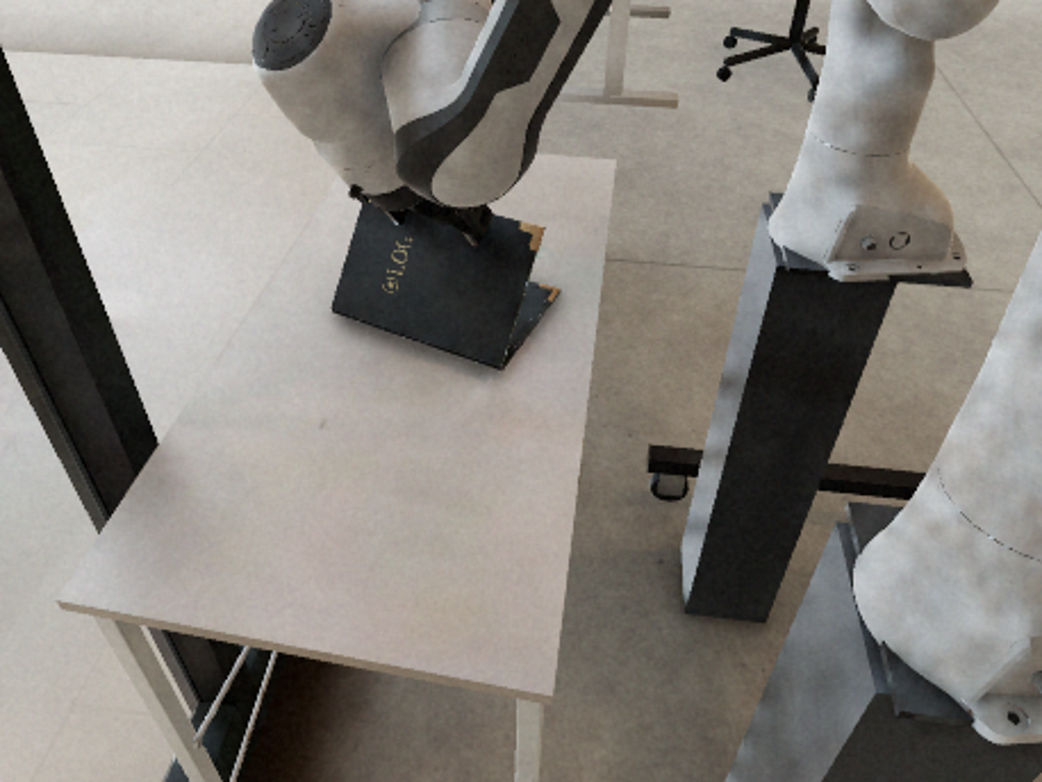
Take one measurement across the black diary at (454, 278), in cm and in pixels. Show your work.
Real size ≈ 23.9 cm
Edge pixels: (348, 246), (550, 307)
Size in the image = √((550 − 348)² + (307 − 246)²) = 211 px
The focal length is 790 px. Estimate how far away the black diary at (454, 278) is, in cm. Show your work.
Depth = focal length × real size ÷ size in the image = 790 × 23.9 ÷ 211 = 89.5 cm
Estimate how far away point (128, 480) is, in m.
0.836
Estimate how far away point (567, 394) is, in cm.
81.3
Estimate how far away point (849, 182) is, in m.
0.875
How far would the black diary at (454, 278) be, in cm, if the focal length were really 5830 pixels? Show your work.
Depth = focal length × real size ÷ size in the image = 5830 × 23.9 ÷ 211 = 660.4 cm
